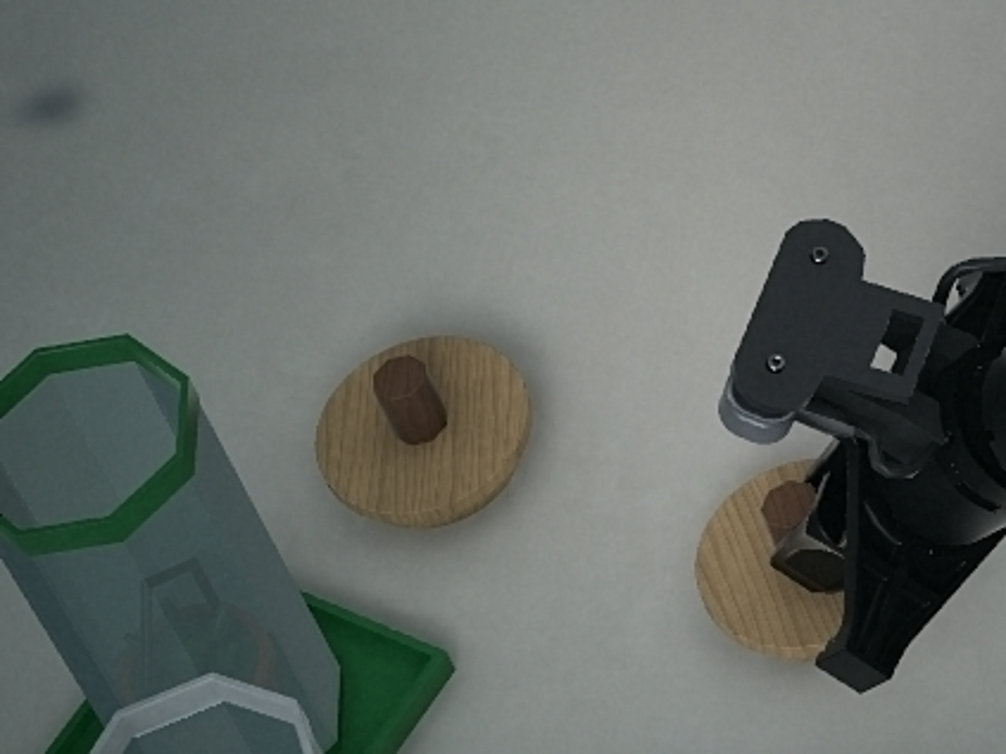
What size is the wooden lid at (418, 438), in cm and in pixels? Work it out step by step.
Actual span ≈ 8.3 cm
Edge pixels: (349, 509), (503, 354)
Span in the image = √((503 - 349)² + (509 - 354)²) = 218 px
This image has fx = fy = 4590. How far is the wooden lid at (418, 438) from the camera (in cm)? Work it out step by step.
Distance = focal length × actual span / span in the image = 4590 × 8.3 / 218 = 174.8 cm
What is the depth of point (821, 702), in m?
1.61
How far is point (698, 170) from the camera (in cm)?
177.8
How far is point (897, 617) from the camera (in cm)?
152.1
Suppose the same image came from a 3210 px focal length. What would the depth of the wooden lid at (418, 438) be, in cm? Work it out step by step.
Distance = focal length × actual span / span in the image = 3210 × 8.3 / 218 = 122.2 cm
